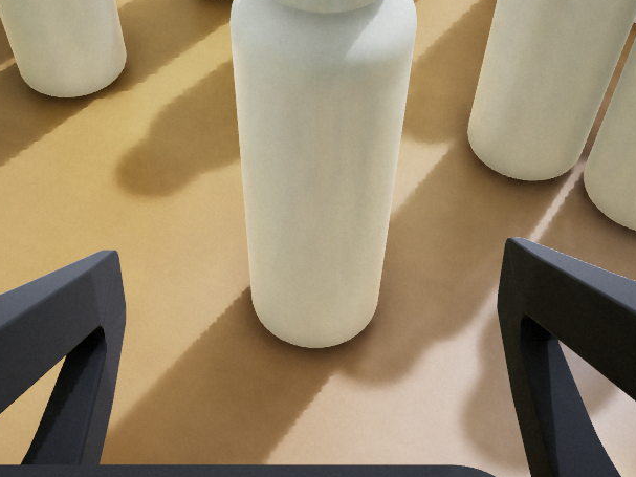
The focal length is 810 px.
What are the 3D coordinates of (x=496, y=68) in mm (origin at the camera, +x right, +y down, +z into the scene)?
(53, -50, 240)

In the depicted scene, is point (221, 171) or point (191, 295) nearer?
point (191, 295)

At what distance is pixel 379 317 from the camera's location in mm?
231

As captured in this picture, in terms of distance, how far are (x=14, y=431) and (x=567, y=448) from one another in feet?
0.48

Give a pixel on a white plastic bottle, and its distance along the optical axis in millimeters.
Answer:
[333,210], 176 millimeters

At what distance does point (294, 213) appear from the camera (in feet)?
0.58

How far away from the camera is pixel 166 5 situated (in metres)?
0.32

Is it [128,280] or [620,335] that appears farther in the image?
[128,280]

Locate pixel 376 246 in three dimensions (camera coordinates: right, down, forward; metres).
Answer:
(0.014, 0.002, 0.197)

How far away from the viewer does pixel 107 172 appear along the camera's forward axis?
26.3 centimetres

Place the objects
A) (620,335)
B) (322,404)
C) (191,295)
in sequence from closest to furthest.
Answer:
(620,335)
(322,404)
(191,295)

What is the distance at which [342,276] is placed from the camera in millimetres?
197

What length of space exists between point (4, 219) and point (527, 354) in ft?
0.60

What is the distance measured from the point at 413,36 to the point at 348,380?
0.10m

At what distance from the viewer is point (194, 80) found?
0.956ft

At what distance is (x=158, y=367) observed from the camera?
0.721 ft

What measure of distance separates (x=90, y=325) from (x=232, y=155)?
15.4 cm

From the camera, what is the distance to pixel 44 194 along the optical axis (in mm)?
257
